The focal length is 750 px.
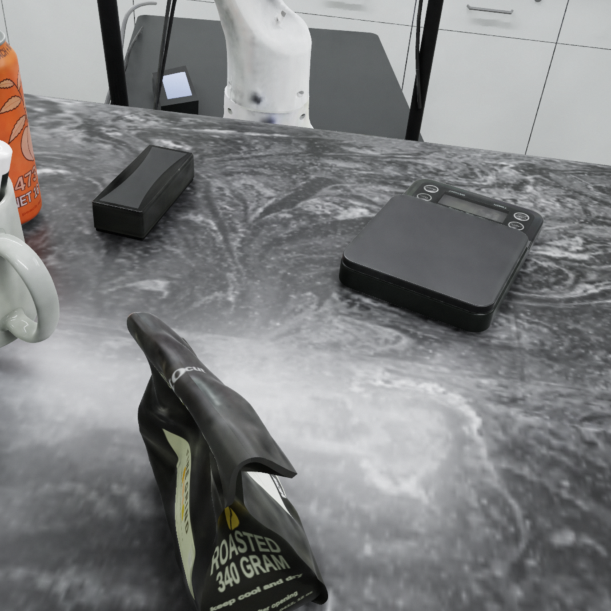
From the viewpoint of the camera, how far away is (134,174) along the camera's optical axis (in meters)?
0.679

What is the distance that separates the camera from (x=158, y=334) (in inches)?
13.95

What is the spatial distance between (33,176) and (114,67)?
2.323 ft

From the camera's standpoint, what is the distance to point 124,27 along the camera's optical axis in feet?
4.840

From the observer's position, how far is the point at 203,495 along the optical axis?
34.2 cm

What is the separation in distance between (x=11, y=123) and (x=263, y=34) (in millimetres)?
374

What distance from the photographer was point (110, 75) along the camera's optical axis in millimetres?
1289

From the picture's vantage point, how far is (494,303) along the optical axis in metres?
0.573

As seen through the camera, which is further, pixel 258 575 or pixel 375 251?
pixel 375 251

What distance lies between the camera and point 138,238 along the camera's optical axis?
64.8 cm

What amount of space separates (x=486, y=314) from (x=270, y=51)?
18.46 inches

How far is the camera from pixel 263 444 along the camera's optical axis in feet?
0.965

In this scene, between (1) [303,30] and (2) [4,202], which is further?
(1) [303,30]

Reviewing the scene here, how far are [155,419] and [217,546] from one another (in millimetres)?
89

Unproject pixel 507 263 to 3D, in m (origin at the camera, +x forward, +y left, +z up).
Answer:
(0.612, -0.165, 0.034)

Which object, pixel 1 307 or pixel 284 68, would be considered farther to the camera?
pixel 284 68

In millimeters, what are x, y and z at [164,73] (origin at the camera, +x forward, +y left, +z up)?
(1429, 267, 441)
